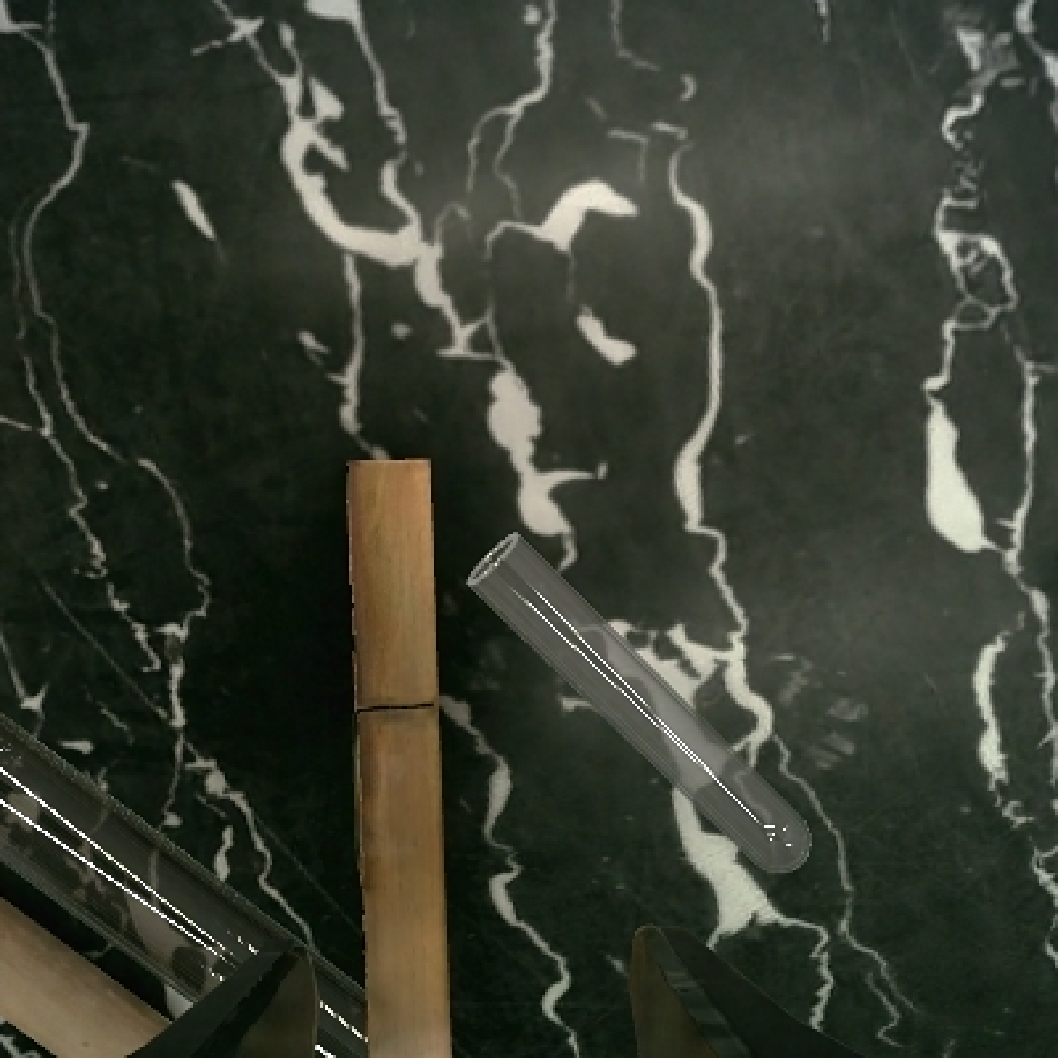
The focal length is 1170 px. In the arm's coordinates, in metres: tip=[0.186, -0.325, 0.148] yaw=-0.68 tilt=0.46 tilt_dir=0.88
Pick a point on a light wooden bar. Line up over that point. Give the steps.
Light wooden bar: at (382, 781)
Spot straight below the gripper: (473, 714)
Error right in the picture ≈ -0.014 m
Error up in the picture ≈ -0.001 m
Picture right, in the arm's axes = (cos(yaw), sin(yaw)) = (cos(-0.68), sin(-0.68)) = (0.778, -0.629)
Picture up, in the arm's axes = (-sin(yaw), cos(yaw)) = (0.629, 0.778)
Move = error right * picture right + error up * picture up = -0.014 * (0.778, -0.629) + (-0.001) * (0.629, 0.778) = (-0.012, 0.008) m
Goal = tip + move = (0.186, -0.325) + (-0.012, 0.008) = (0.174, -0.317) m
Length of the move = sqrt((-0.012)^2 + 0.008^2) = 0.014 m
Lined up to begin with (within 0.02 m)? 0.014 < 0.02, so yes
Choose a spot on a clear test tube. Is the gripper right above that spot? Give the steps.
Clear test tube: at (601, 667)
Spot straight below the gripper: (473, 714)
Error right in the picture ≈ 0.021 m
Error up in the picture ≈ 0.012 m
Picture right, in the arm's axes = (cos(yaw), sin(yaw)) = (cos(-0.68), sin(-0.68)) = (0.778, -0.629)
Picture up, in the arm's axes = (-sin(yaw), cos(yaw)) = (0.629, 0.778)
Move = error right * picture right + error up * picture up = 0.021 * (0.778, -0.629) + 0.012 * (0.629, 0.778) = (0.024, -0.004) m
Goal = tip + move = (0.186, -0.325) + (0.024, -0.004) = (0.210, -0.329) m
Length of the move = sqrt(0.024^2 + (-0.004)^2) = 0.024 m
Lined up (within 0.02 m)? 0.024 >= 0.02, so no
